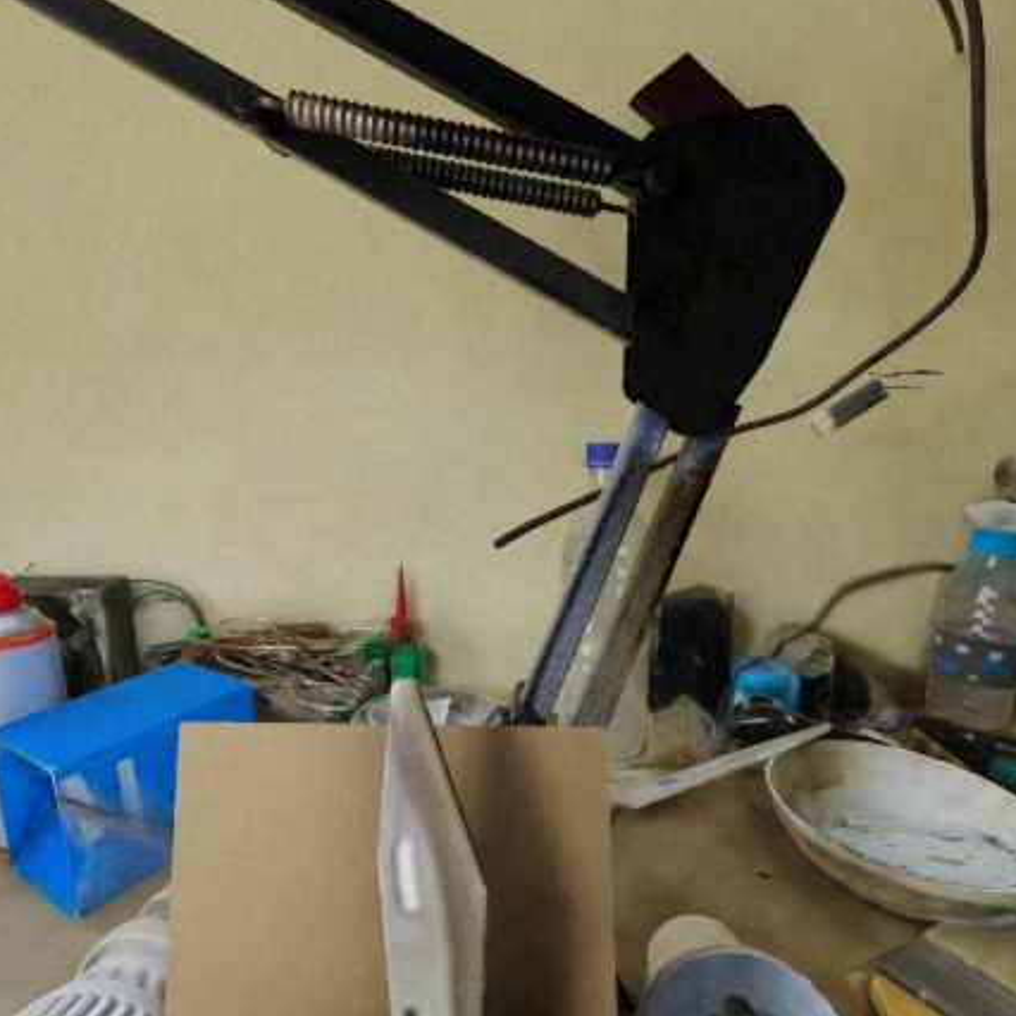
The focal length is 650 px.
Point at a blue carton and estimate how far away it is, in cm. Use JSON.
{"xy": [103, 766], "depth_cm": 32.9}
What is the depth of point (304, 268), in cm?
46.7
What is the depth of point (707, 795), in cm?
42.9
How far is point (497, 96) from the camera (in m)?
0.16
